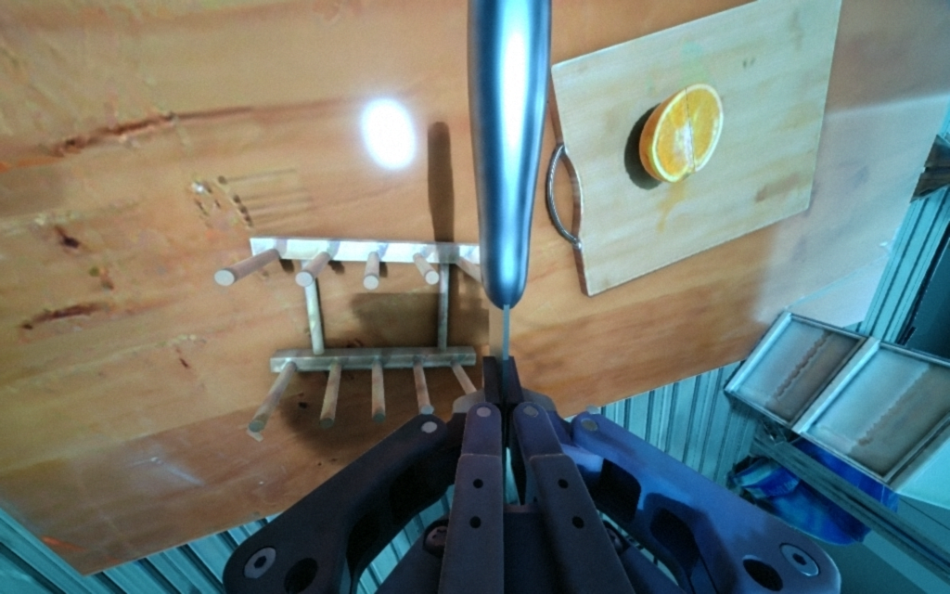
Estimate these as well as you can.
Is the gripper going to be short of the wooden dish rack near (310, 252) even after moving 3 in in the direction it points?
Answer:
yes
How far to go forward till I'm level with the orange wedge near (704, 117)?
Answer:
7.2 in
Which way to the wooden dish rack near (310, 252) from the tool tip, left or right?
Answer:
left
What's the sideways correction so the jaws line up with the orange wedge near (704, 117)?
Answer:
right 7.9 in
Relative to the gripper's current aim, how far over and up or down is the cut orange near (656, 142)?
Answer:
right 6.0 in, up 5.0 in
